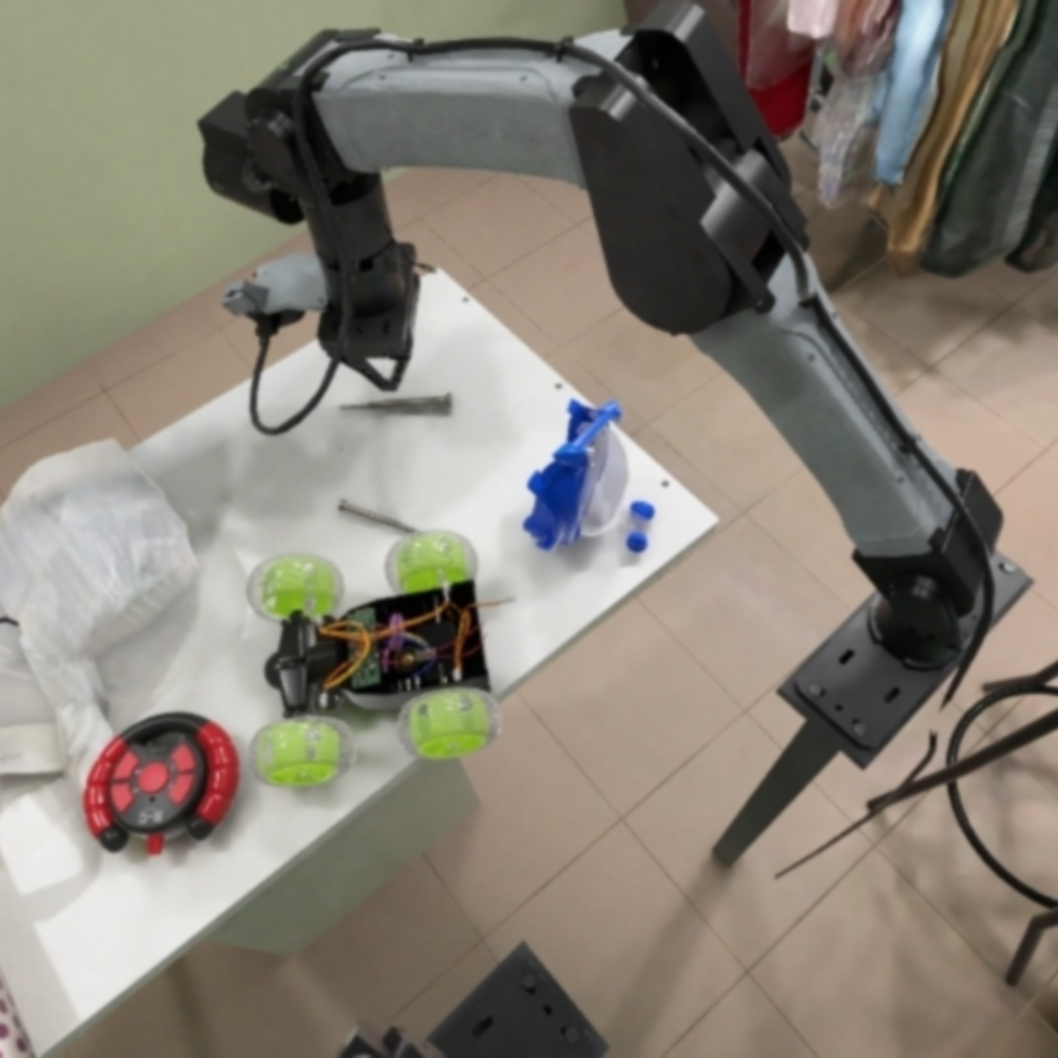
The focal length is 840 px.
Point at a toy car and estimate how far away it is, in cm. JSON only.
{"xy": [463, 709], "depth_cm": 55.1}
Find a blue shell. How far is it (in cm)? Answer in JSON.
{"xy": [583, 495], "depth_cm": 61.4}
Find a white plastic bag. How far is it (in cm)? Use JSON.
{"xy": [76, 550], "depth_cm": 59.3}
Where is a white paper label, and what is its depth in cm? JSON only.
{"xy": [41, 754], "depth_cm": 60.7}
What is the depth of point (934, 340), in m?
2.044
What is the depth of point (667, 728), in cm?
159.5
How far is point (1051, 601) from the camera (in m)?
1.691
